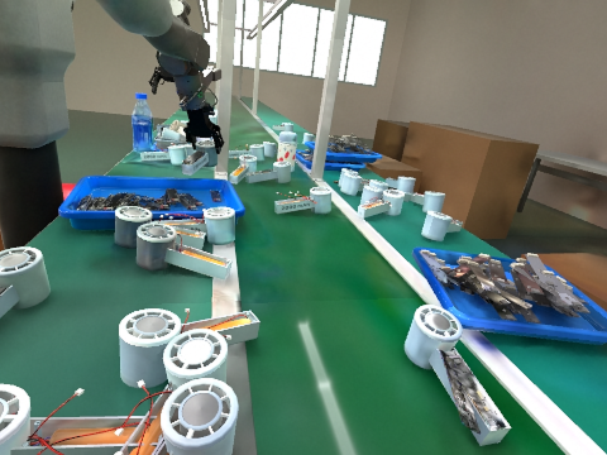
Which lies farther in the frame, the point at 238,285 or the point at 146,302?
the point at 238,285

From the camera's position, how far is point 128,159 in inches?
46.97

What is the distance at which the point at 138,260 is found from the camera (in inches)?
22.03

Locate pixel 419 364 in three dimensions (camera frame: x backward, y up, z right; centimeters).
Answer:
(-43.6, -17.2, 14.5)

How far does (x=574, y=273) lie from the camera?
1.324m

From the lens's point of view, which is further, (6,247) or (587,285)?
(587,285)

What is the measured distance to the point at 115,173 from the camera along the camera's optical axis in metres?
1.030

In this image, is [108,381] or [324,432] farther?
[108,381]

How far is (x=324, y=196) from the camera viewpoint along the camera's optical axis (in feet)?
2.939

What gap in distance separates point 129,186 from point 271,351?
2.067 ft

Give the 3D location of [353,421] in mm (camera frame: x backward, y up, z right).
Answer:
(-357, -198, 51)

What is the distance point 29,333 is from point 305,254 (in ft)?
1.425

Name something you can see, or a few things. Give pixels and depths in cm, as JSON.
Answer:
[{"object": "grey post", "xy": [229, 17], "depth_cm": 101.3}]

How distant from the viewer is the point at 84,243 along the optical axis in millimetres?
626

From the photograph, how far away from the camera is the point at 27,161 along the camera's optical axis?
0.761 metres

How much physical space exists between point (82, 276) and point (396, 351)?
467 mm

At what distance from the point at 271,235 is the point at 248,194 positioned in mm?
294

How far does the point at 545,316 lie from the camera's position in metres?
0.541
